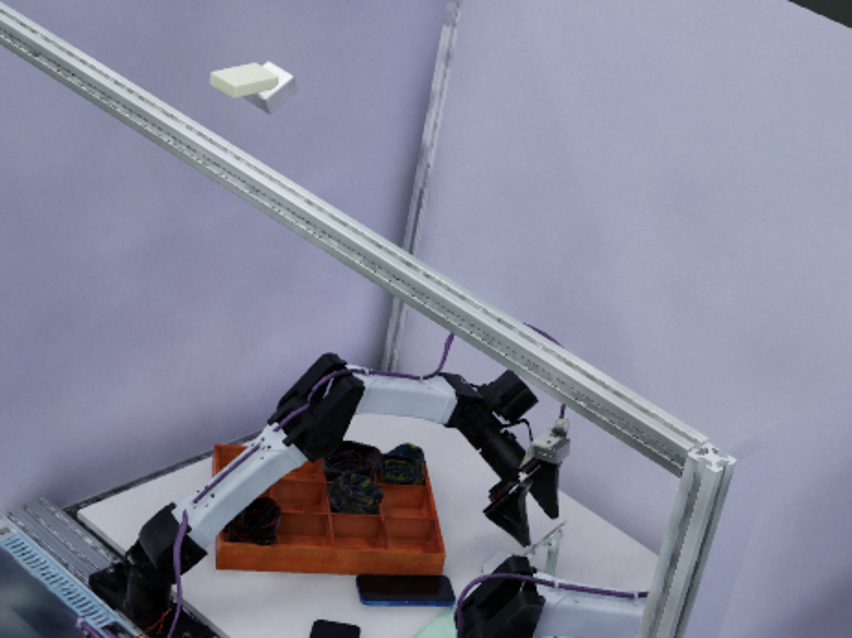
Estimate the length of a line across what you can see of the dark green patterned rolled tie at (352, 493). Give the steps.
Actual size ≈ 8.8 cm
Endpoints: (326, 493), (383, 493)
Size in the image = 383 − 326 = 57 px
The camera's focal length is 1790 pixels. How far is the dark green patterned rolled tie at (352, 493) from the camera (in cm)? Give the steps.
Depth = focal length × actual size / size in the image = 1790 × 8.8 / 57 = 276.4 cm
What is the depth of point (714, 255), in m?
2.717
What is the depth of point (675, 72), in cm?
267.4
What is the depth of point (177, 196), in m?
2.687
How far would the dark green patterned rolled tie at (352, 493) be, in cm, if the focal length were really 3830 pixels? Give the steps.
Depth = focal length × actual size / size in the image = 3830 × 8.8 / 57 = 591.3 cm
